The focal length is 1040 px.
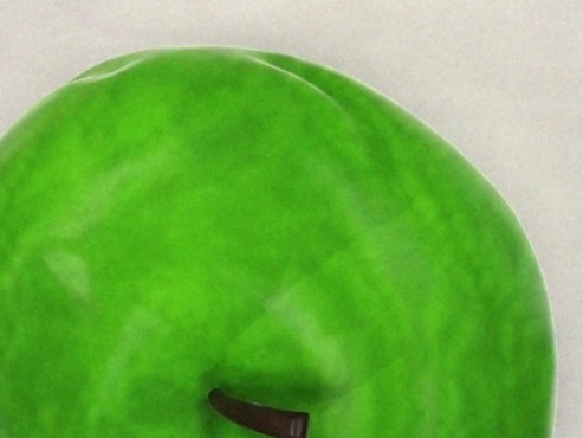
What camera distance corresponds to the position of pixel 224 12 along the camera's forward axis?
176 millimetres

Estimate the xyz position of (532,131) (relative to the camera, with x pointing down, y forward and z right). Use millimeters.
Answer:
(-15, 175, 41)

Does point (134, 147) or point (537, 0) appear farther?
point (537, 0)

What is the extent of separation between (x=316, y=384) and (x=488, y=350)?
0.018 metres

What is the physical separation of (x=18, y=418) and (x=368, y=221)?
0.040 m

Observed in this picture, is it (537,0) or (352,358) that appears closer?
(352,358)

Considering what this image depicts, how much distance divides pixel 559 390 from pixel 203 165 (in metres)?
0.093

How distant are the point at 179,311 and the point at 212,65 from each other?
0.028 metres

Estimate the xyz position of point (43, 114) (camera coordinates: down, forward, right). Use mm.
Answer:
(-12, 116, -28)

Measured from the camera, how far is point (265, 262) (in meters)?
0.105

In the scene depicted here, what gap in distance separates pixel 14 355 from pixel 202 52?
40 mm

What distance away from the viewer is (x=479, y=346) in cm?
10.6

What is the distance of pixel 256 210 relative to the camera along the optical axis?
105 mm

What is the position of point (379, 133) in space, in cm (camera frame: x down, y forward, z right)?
(-0.9, 11.2, 0.9)

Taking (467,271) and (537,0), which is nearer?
(467,271)

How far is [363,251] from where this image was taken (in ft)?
0.342

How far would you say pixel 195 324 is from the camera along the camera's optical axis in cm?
10.7

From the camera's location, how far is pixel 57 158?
10.9 cm

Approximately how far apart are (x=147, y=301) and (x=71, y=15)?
8.6cm

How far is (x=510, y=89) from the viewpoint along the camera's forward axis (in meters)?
0.175

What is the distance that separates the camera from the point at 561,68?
17.6 centimetres
